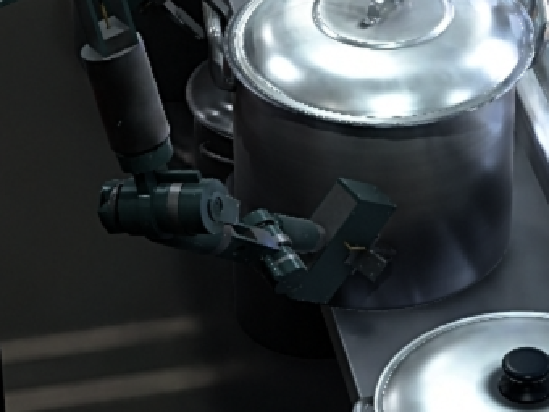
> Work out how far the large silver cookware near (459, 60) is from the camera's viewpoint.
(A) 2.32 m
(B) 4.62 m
(B) 4.62 m
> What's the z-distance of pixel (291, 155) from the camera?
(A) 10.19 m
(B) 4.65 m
(B) 4.65 m
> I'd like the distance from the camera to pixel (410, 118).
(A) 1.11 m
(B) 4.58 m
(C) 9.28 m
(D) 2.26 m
(B) 4.58 m
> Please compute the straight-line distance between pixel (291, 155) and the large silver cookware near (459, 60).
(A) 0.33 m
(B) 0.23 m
(B) 0.23 m
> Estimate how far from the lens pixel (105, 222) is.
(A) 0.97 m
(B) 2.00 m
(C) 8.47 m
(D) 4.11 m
(D) 4.11 m
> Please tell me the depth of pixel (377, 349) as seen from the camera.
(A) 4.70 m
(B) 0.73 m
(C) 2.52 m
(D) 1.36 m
(A) 4.70 m
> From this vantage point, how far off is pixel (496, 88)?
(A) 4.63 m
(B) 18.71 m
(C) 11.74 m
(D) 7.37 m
(A) 4.63 m
